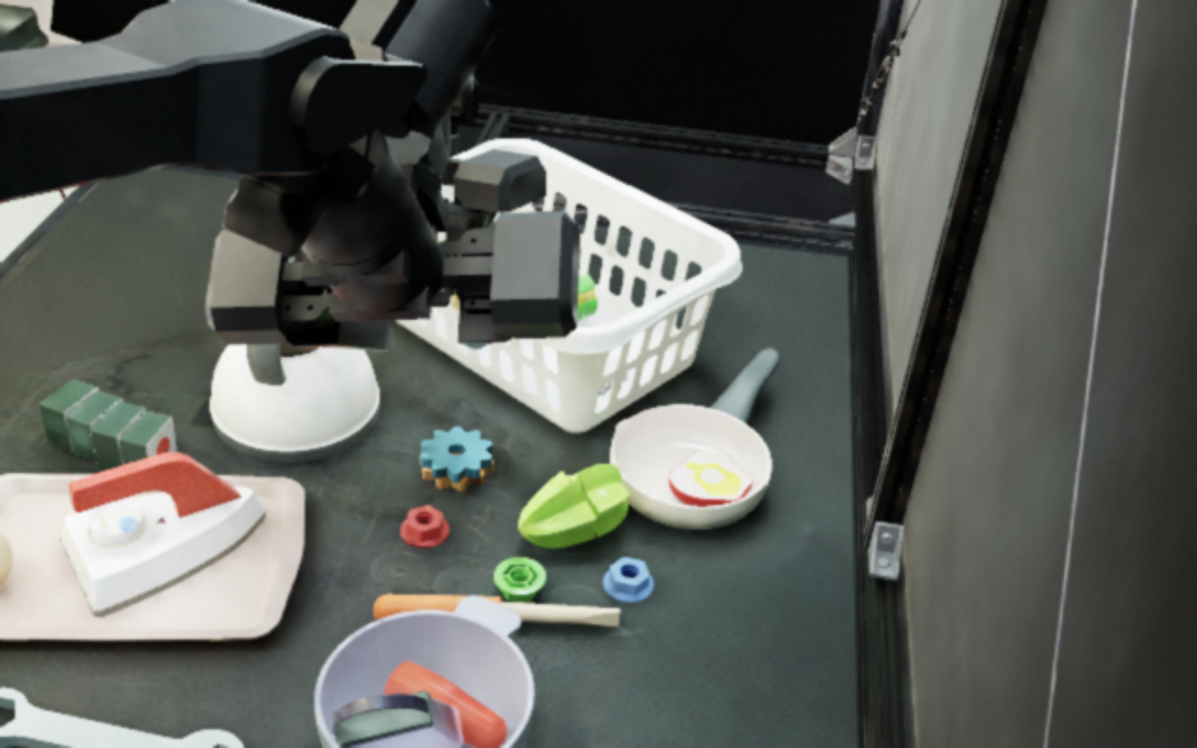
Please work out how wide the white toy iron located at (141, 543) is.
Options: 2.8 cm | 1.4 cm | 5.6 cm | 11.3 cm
11.3 cm
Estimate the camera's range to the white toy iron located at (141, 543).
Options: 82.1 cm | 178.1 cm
82.1 cm
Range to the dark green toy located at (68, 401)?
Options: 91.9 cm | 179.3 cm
91.9 cm
